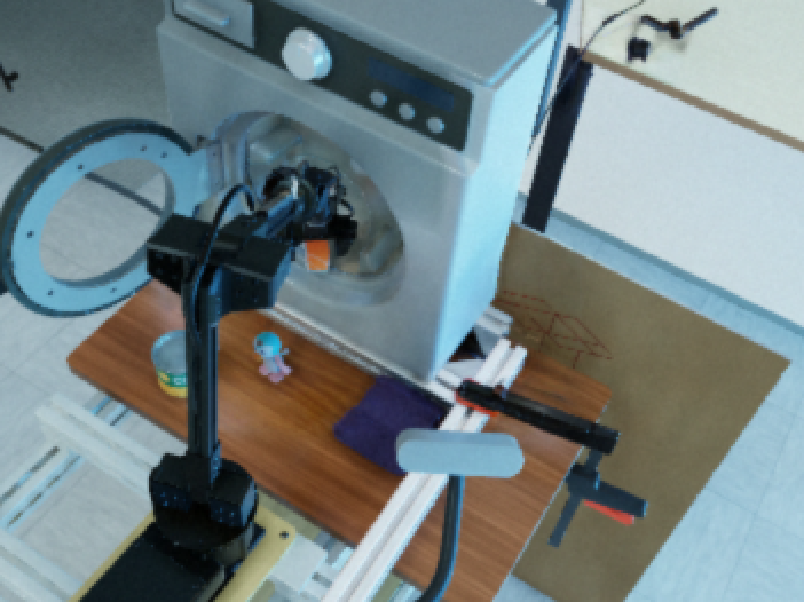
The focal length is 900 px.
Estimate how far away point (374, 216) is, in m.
1.137
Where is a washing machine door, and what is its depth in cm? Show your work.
Location: (85, 225)
Edges: (29, 308), (159, 123)
Size in pixels = sqrt((159 - 29)^2 + (308 - 123)^2) = 226 px
True size: about 24.5 cm
Depth = focal length * true size / size in pixels = 900 * 24.5 / 226 = 97.6 cm
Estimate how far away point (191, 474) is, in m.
0.824
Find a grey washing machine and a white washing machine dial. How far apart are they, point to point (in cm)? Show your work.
Grey washing machine: at (379, 3), depth: about 83.4 cm
White washing machine dial: at (301, 62), depth: about 85.5 cm
Offset across the image: about 9.1 cm
Depth offset = 85.5 - 83.4 = 2.1 cm
Total distance = sqrt(offset across the image^2 + depth offset^2) = sqrt(9.1^2 + 2.1^2) = 9.3 cm
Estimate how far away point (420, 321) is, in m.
1.036
